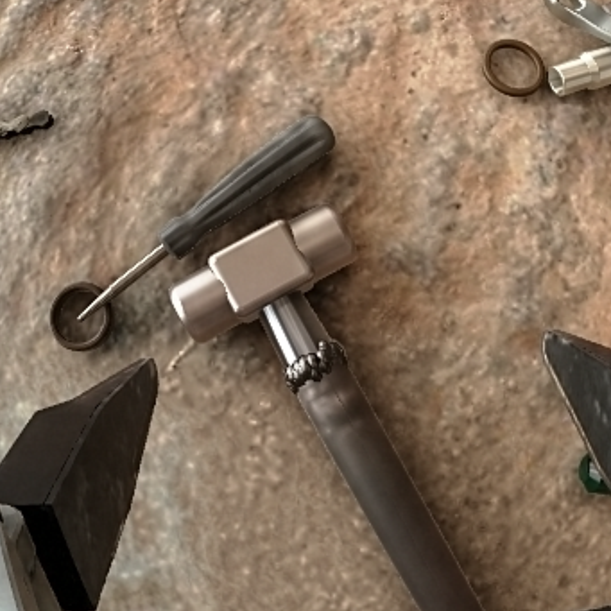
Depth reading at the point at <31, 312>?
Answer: I'd estimate 29.0 centimetres.
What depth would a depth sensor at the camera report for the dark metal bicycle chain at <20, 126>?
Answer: The camera is 29.3 centimetres from the dark metal bicycle chain at <20, 126>.
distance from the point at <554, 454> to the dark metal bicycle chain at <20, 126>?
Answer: Straight line: 30.6 centimetres.
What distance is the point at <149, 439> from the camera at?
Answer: Depth: 28.2 centimetres.
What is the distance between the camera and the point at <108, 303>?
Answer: About 28.2 centimetres.
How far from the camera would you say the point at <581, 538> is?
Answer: 27.2 centimetres.
